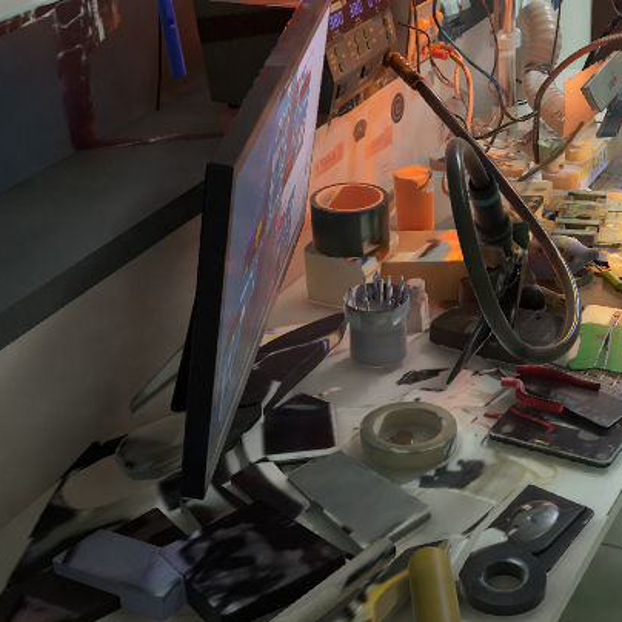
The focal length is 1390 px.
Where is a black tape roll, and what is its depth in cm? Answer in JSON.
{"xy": [481, 599], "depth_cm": 123.2}
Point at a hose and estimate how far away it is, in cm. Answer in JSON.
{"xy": [464, 145], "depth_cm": 138.5}
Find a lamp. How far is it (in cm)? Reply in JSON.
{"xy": [610, 93], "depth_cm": 179.0}
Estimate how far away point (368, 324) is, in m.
1.587
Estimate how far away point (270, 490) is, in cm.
140.0
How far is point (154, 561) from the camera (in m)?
1.265
